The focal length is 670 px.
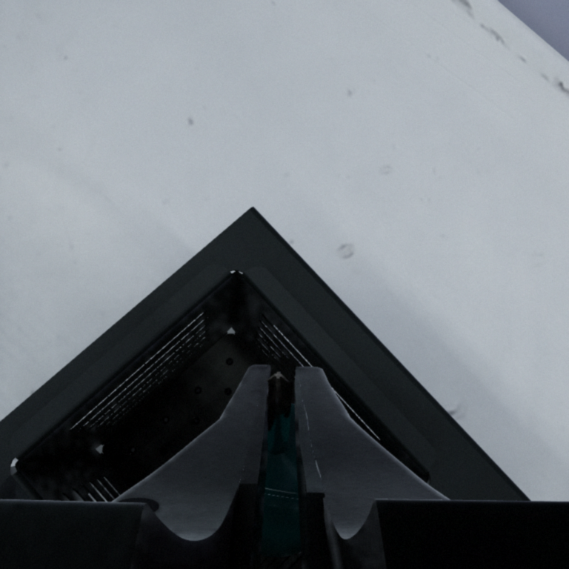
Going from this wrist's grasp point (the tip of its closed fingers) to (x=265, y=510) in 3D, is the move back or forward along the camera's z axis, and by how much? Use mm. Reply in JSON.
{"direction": "forward", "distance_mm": 27}

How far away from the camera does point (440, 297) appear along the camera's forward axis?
1.060 ft

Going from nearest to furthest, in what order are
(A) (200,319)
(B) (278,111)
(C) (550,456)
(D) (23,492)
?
1. (D) (23,492)
2. (A) (200,319)
3. (C) (550,456)
4. (B) (278,111)

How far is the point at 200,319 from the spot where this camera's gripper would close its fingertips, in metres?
0.062

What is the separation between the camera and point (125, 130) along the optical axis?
1.074 ft

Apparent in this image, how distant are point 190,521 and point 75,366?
0.111 meters

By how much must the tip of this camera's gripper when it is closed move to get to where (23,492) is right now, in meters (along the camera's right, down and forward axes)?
(-0.063, 0.032, 0.017)

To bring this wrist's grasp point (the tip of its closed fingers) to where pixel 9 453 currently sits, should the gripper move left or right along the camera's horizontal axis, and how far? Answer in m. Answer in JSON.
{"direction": "left", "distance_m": 0.067}

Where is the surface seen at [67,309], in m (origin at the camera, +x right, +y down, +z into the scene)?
(-0.099, 0.011, 0.307)

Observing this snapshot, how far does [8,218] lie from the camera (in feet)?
1.027

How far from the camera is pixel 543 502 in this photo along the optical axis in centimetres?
3.8

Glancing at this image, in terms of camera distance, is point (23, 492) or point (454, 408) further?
point (454, 408)

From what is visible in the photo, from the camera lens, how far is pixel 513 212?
1.101 feet

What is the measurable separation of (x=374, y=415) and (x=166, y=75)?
0.225m

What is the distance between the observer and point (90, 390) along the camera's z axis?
17.2 centimetres

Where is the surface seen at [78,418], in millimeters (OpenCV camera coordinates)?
(-56, 36, 182)

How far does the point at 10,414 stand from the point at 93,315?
139 millimetres

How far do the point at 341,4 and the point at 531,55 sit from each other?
10.4 centimetres

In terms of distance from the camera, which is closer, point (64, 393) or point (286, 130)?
point (64, 393)

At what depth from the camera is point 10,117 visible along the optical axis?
1.062ft

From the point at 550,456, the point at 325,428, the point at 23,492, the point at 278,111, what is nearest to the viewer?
the point at 325,428

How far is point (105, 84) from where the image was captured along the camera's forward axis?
33.1cm

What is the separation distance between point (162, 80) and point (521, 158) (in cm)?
18.5

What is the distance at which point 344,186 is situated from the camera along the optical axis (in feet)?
1.085

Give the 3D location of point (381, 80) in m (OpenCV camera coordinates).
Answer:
(0.050, -0.104, 0.345)

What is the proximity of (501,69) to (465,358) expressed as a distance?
154mm

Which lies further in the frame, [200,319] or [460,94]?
[460,94]
